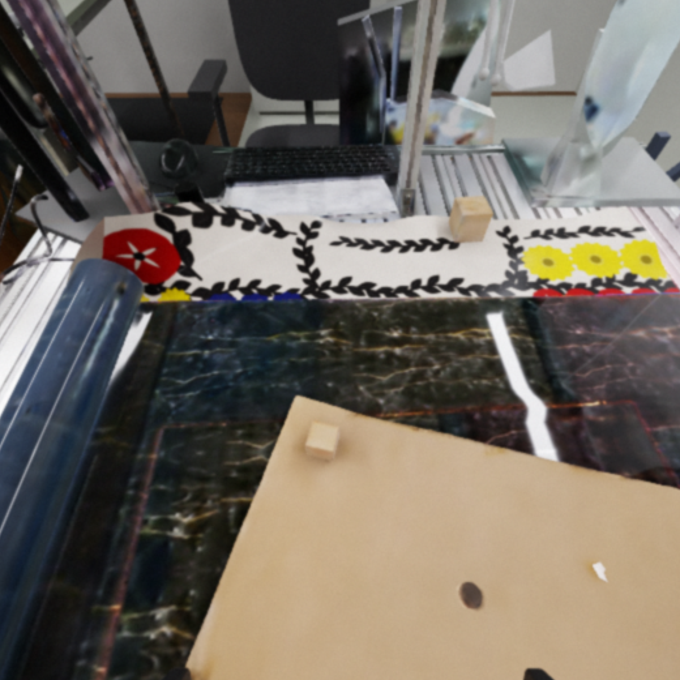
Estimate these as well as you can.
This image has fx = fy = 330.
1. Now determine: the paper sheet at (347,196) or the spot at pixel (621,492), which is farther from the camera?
the paper sheet at (347,196)
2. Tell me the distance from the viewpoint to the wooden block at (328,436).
around 33.1cm
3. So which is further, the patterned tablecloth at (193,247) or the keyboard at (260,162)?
the keyboard
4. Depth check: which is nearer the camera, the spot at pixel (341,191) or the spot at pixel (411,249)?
the spot at pixel (411,249)
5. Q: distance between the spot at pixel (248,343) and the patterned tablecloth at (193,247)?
around 17.8cm
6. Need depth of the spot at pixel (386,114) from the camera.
around 84.3cm
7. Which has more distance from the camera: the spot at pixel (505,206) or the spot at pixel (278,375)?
the spot at pixel (505,206)
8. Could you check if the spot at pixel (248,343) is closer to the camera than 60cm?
yes
